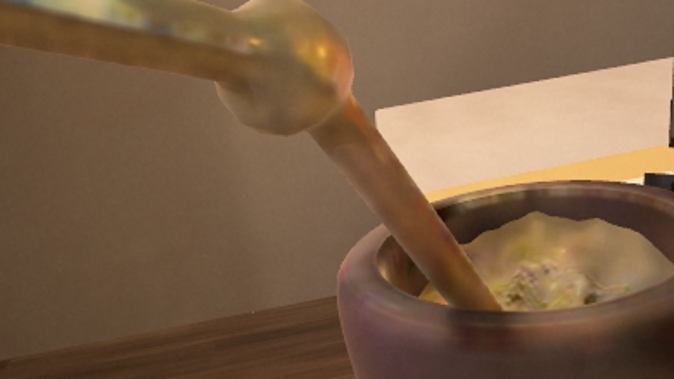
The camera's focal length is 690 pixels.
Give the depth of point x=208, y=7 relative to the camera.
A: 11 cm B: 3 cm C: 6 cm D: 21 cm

C: 6 cm

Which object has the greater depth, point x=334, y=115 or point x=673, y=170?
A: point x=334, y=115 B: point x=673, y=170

B: point x=673, y=170

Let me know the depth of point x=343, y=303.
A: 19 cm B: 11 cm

B: 11 cm

